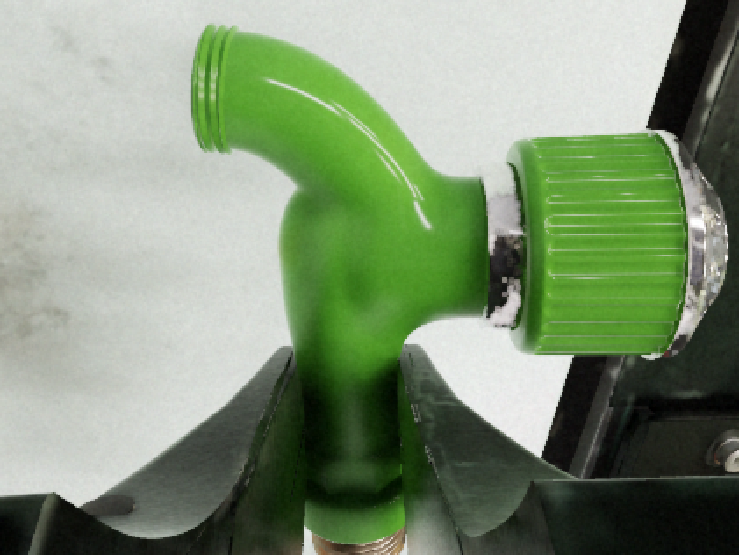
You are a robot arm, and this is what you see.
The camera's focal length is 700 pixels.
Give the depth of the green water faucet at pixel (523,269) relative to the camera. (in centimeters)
10.7
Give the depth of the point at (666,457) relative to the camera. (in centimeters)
24.0
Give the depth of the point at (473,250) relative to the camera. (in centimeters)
10.9
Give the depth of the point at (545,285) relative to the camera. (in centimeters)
10.4
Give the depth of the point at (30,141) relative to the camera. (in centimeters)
16.5
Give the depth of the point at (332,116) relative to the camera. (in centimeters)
10.3
